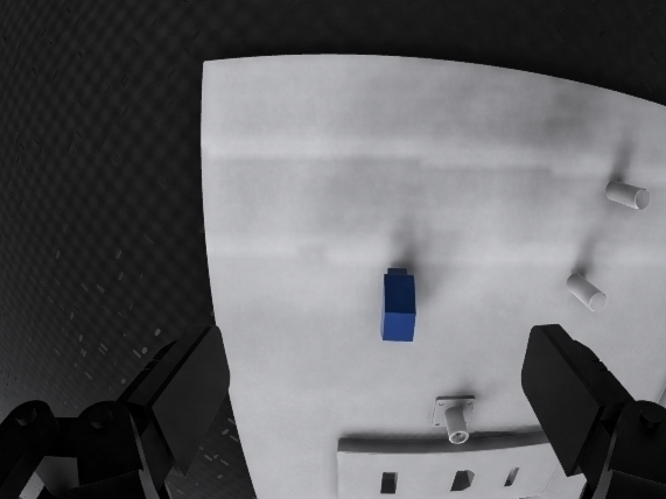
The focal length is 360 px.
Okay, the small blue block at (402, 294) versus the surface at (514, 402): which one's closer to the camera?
small blue block at (402, 294)

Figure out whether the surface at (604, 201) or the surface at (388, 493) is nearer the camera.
surface at (604, 201)

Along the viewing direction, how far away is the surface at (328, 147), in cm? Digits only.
11.7

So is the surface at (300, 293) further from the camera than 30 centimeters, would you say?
Nope.

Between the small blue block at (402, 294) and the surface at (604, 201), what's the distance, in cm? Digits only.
8.6

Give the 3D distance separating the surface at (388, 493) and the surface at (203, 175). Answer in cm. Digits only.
17.1

